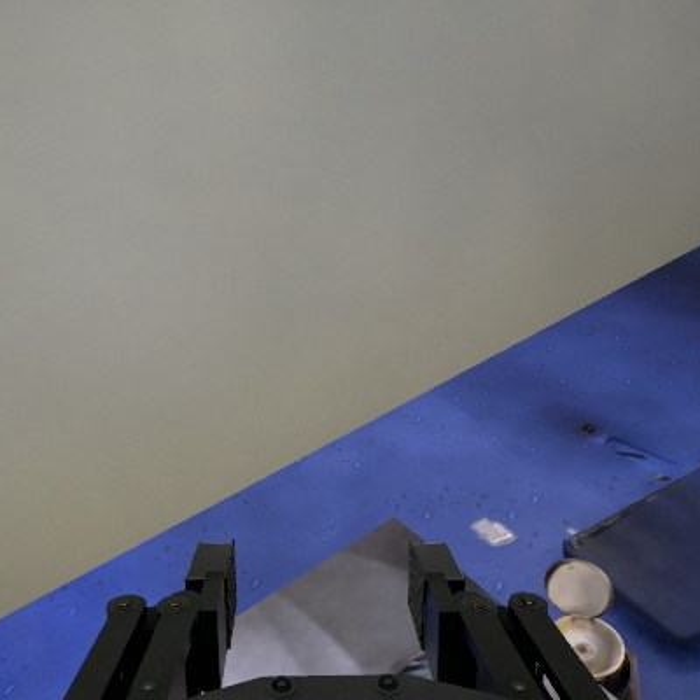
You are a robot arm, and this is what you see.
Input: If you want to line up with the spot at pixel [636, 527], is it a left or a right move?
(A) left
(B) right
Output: B
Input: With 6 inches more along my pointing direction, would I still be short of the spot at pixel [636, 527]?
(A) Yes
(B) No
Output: A
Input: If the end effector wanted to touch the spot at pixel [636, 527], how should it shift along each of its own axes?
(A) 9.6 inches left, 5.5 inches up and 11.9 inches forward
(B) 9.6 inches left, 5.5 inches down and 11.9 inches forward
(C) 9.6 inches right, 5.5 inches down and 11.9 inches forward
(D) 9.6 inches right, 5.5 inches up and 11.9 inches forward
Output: C
